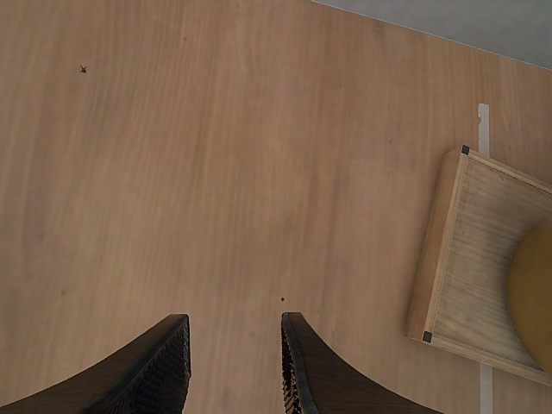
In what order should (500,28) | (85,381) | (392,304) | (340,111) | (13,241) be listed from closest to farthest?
(85,381)
(13,241)
(392,304)
(340,111)
(500,28)

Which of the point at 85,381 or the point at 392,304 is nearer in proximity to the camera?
the point at 85,381

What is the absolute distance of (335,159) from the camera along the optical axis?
288 mm

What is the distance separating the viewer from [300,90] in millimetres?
293

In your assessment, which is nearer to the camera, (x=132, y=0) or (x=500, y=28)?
(x=132, y=0)

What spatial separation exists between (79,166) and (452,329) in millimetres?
289

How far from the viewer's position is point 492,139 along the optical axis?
1.077 ft

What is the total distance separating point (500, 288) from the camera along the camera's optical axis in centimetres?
27.3

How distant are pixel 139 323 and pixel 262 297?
8.4 cm

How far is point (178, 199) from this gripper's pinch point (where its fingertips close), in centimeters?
15.8

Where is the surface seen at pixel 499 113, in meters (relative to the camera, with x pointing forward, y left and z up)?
(0.336, -0.213, 0.089)

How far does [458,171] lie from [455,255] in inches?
2.68

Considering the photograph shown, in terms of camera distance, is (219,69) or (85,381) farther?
(219,69)

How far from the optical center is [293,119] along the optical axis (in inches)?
11.27

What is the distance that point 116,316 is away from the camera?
230mm

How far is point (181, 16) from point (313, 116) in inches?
5.20

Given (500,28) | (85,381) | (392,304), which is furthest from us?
(500,28)

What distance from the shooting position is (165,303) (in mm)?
238

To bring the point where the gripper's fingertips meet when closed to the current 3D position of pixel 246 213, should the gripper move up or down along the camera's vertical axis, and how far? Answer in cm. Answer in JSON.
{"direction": "up", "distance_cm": 3.8}

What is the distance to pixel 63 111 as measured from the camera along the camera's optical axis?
0.812ft

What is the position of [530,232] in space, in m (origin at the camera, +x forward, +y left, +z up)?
(0.275, -0.199, -0.020)

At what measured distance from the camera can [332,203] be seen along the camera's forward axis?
28.0cm

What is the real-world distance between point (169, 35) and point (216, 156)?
10.4 centimetres

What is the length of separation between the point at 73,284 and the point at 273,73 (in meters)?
0.21

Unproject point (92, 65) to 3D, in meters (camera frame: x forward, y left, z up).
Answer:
(0.258, 0.134, 0.103)

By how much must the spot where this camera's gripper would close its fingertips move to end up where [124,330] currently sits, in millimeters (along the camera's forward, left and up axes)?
(115, 87, -38)

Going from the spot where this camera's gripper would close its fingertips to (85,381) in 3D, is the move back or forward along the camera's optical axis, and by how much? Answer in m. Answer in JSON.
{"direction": "back", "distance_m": 0.045}
